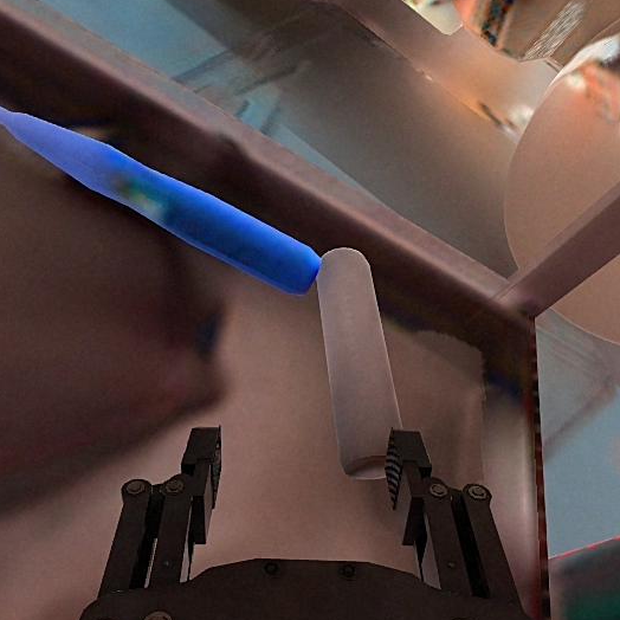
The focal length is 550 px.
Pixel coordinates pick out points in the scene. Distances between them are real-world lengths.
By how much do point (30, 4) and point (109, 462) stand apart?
266 mm

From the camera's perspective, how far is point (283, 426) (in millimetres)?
280

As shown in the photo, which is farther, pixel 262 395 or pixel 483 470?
pixel 483 470

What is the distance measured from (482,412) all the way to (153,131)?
0.277 m

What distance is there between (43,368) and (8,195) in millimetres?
103

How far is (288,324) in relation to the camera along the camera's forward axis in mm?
322

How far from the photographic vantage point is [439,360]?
36.4 centimetres

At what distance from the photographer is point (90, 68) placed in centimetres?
33.9

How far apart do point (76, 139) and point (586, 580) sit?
16.66 inches

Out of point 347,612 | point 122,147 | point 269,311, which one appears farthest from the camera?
point 122,147

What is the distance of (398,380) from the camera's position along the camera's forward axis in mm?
336

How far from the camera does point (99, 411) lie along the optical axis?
24.2 centimetres

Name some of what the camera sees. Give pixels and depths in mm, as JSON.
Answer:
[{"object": "grey-brown cylinder", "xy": [357, 342], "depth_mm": 293}, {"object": "blue screwdriver", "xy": [108, 165], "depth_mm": 299}]

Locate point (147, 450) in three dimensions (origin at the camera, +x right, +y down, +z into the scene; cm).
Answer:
(-7.2, 6.2, 24.1)

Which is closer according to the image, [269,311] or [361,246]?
[269,311]

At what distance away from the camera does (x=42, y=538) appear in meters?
0.204

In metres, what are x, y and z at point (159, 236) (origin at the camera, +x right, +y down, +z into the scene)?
(-0.086, -0.042, 0.317)

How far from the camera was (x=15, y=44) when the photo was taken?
340 mm
